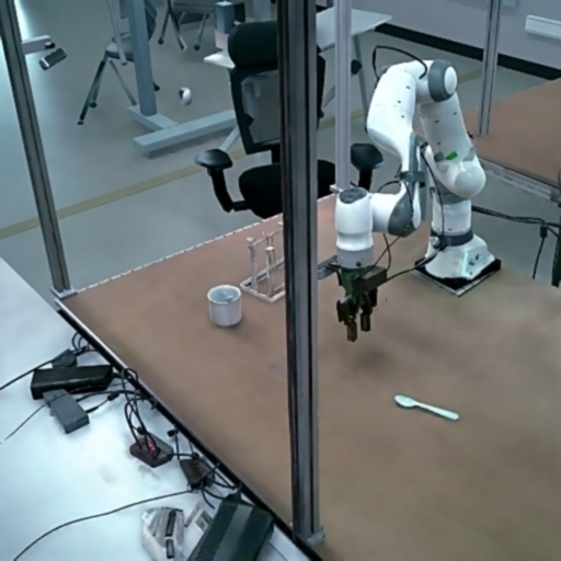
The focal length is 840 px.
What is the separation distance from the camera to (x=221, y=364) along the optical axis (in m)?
2.259

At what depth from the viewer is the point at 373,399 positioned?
2112mm

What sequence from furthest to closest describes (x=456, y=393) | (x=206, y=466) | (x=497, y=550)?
1. (x=456, y=393)
2. (x=206, y=466)
3. (x=497, y=550)

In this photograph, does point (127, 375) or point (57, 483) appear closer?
point (57, 483)

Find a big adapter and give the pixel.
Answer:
(101, 373)

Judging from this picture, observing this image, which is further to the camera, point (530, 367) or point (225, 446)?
point (530, 367)

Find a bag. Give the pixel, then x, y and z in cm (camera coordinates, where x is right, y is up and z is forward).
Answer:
(155, 527), at (-26.6, -52.3, 178.9)

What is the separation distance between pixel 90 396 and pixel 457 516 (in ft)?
3.190

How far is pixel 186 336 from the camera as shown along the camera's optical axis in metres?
2.373

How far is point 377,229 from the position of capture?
2.032 m

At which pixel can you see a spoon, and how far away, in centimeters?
(445,413), 204.6 centimeters

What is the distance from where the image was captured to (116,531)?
5.903ft

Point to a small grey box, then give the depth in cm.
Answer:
(70, 409), 210.5 cm

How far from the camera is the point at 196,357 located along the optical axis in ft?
7.507

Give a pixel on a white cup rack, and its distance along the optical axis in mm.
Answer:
(253, 256), 2470 mm

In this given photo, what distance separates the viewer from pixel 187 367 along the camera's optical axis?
2252mm

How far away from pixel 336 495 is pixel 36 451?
73.1 centimetres

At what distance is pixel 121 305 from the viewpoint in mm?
2527

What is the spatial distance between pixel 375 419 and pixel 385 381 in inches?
5.82

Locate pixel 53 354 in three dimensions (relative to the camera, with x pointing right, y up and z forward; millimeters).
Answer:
(-634, -206, 2357)

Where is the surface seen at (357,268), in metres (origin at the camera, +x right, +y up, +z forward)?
(0.184, 0.027, 2.007)

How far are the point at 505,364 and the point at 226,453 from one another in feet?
2.554
